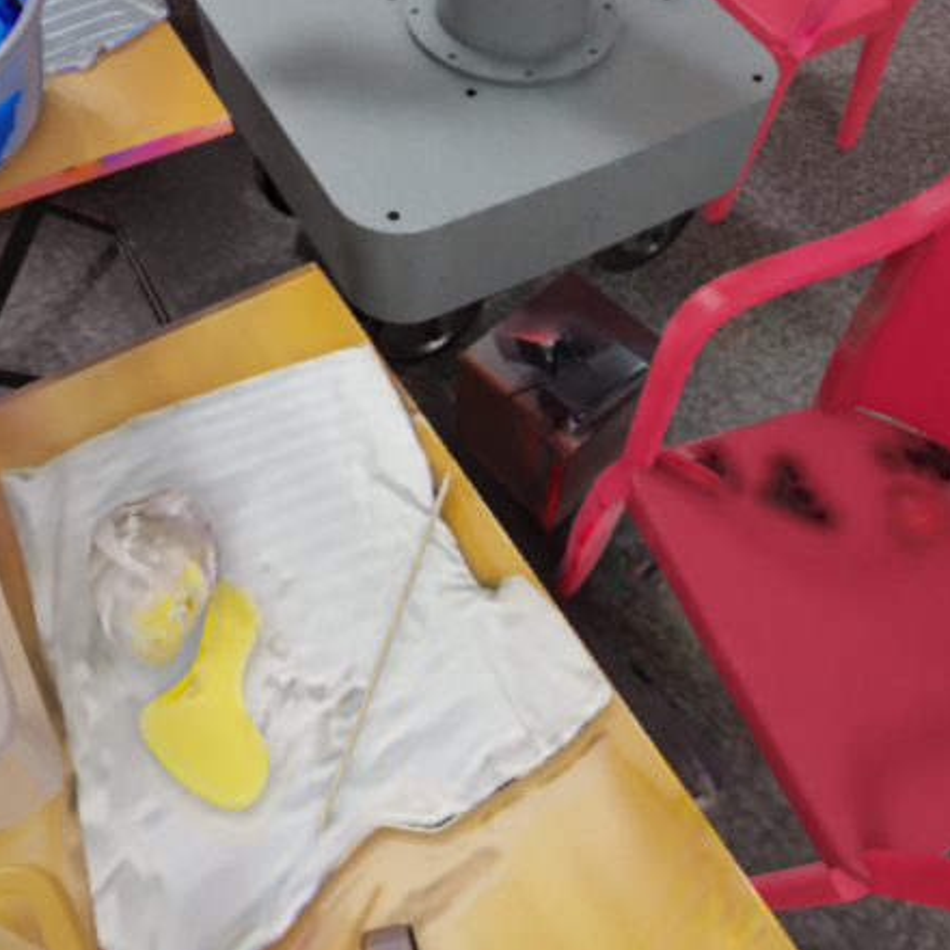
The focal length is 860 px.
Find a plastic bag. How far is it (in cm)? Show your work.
Location: (171, 551)
Endpoints: (151, 492), (151, 664)
Apparent size = 664 - 492 = 172 px
Actual size ~ 10.6 cm
Distance = focal length * actual size / apparent size = 860 * 10.6 / 172 = 53.0 cm
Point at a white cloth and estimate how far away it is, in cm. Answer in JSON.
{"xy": [283, 454], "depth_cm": 57.2}
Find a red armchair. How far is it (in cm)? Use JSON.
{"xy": [894, 635], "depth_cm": 73.8}
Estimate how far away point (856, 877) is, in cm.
65.0
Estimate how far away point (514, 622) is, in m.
0.528
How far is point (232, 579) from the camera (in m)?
0.528
